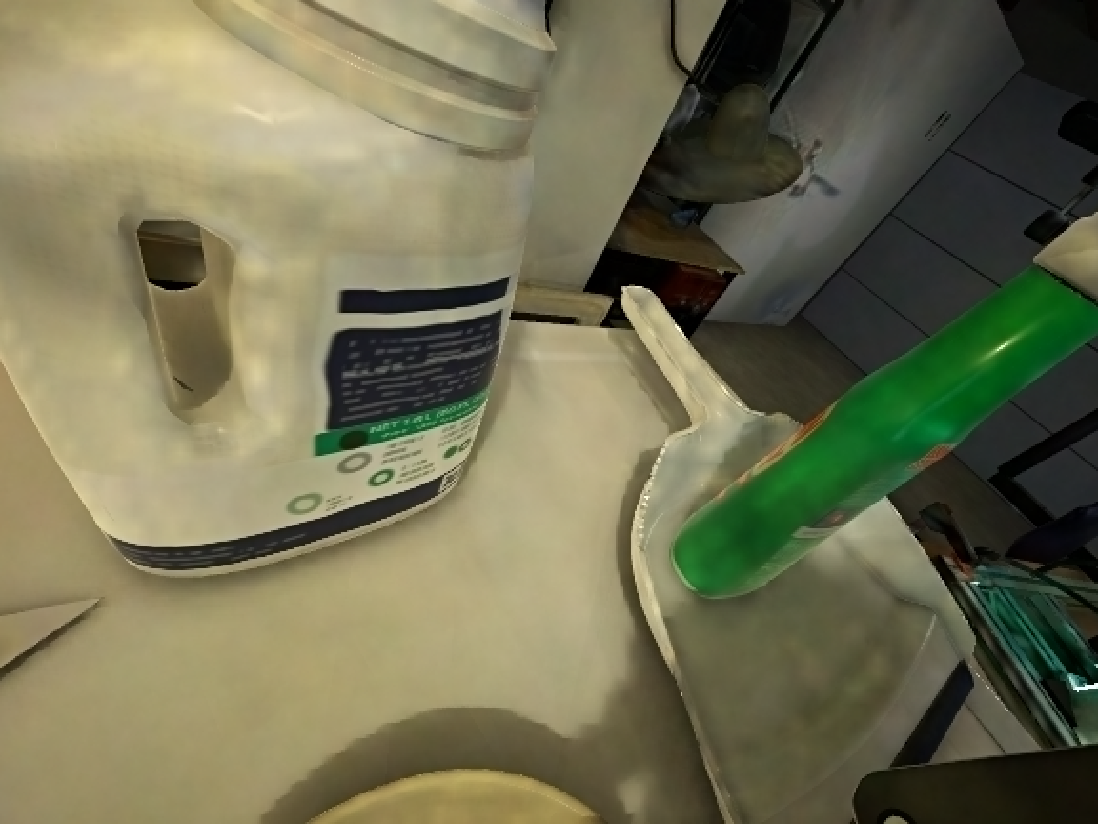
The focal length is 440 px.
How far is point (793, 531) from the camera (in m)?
0.212
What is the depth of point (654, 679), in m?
0.206
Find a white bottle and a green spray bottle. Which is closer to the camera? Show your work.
White bottle: at (363, 411), depth ≈ 13.8 cm
Green spray bottle: at (774, 504), depth ≈ 21.1 cm
Depths: 13.8 < 21.1
Closer to the camera: white bottle
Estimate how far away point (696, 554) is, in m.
0.238
